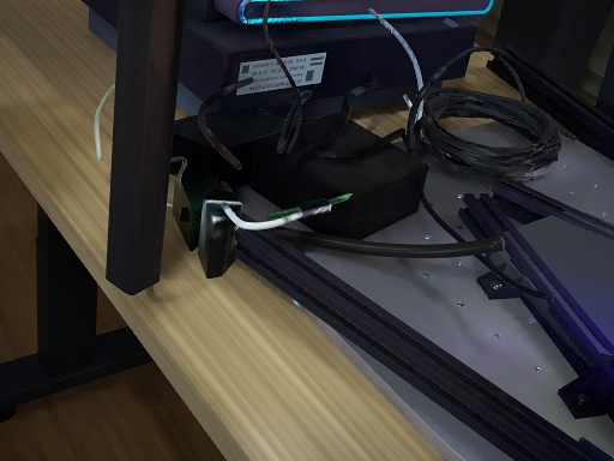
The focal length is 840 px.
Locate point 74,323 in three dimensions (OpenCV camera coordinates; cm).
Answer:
(-38.0, 15.2, 138.0)

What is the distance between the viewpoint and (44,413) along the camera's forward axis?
4.782ft

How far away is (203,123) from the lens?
701 mm

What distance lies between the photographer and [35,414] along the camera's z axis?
1.45 metres

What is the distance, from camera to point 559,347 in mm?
627

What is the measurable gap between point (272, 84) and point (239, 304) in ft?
0.84

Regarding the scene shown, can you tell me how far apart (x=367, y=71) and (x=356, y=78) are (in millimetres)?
14

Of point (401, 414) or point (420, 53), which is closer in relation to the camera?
point (401, 414)

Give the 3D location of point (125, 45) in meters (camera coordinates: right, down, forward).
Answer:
(-0.113, -0.115, 0.524)

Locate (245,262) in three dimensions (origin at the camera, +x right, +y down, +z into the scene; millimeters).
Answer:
(-48, 25, 650)

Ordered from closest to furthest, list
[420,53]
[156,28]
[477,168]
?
[156,28], [477,168], [420,53]

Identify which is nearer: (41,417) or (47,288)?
(47,288)

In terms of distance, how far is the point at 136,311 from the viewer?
608 mm

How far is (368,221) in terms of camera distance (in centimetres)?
69.7

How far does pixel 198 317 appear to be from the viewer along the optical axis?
1.999ft

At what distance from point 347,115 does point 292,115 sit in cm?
6.3

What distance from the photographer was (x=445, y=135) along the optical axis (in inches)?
32.66

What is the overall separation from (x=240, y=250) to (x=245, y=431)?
16.7 centimetres

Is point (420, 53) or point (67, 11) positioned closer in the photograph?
point (420, 53)

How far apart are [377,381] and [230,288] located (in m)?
0.14

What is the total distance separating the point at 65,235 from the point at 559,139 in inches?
19.43

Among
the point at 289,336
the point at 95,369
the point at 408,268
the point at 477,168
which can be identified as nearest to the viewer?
the point at 289,336

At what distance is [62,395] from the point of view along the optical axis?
1.50m
